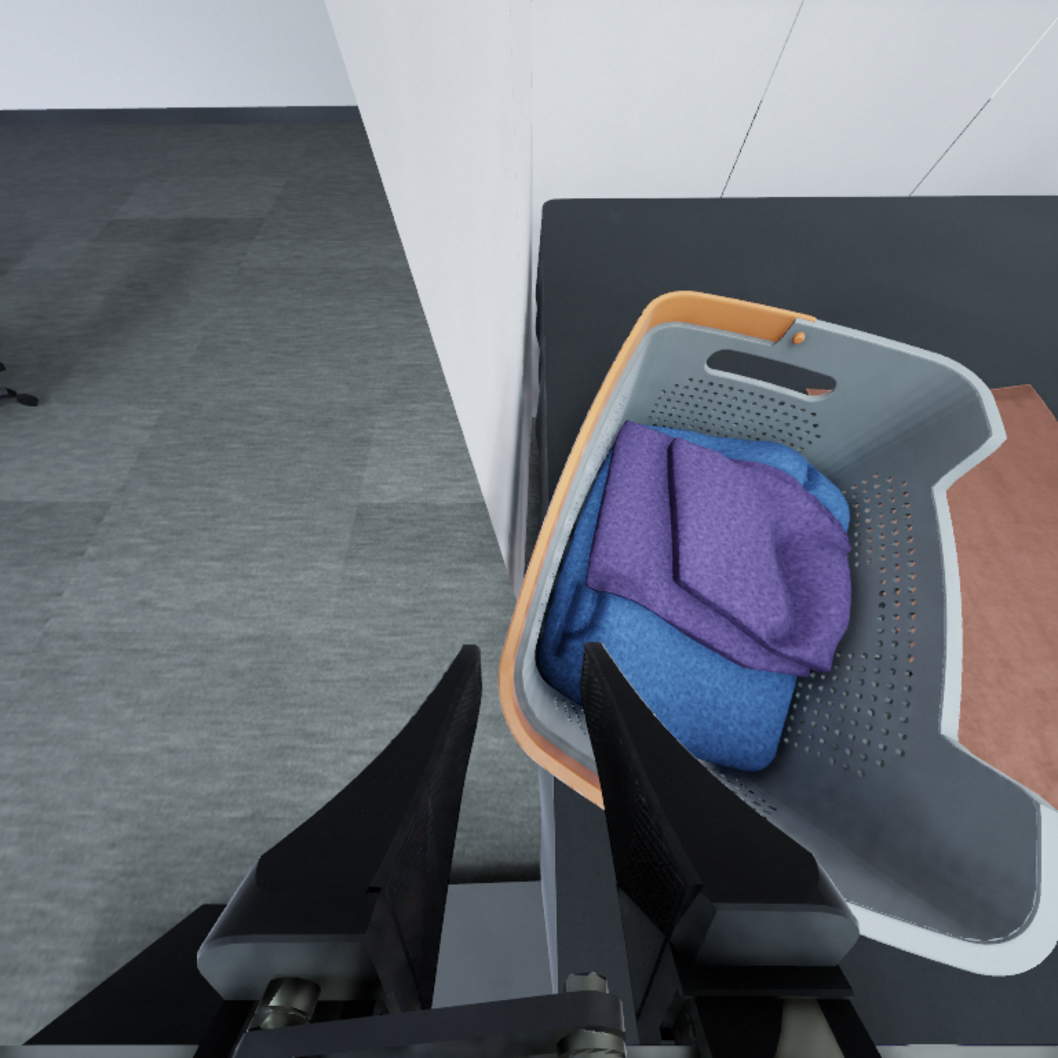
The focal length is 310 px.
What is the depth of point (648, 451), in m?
0.348
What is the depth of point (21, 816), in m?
0.895
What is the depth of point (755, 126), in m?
0.596
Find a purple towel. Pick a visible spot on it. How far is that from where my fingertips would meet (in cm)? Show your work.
Where the fingertips would meet: pixel (532, 664), depth: about 11.3 cm
Purple towel: pixel (765, 544), depth: about 28.7 cm
Forward = object depth - fingertip depth = 28.7 - 11.3 = 17.4 cm
Right of the fingertips: about 21.8 cm
Down from the fingertips: about -3.4 cm
Straight-line distance = sqrt(forward^2 + right^2 + down^2) = sqrt(17.4^2 + 21.8^2 + (-3.4)^2) = 28.1 cm
